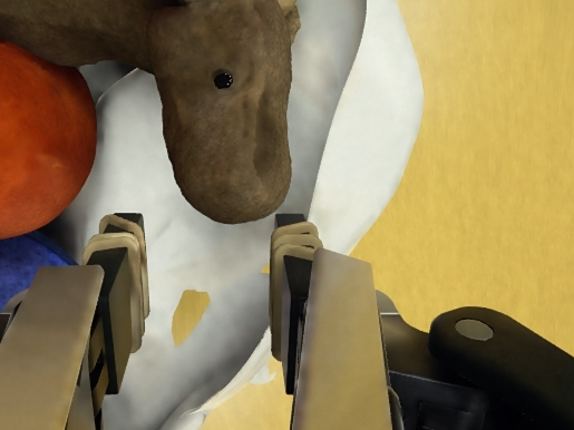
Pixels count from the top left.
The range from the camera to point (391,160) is 197 mm.
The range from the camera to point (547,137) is 396 mm.
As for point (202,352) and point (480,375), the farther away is point (202,352).
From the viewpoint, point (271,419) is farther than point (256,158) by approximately 212 mm.
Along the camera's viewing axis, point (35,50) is 183 mm out.
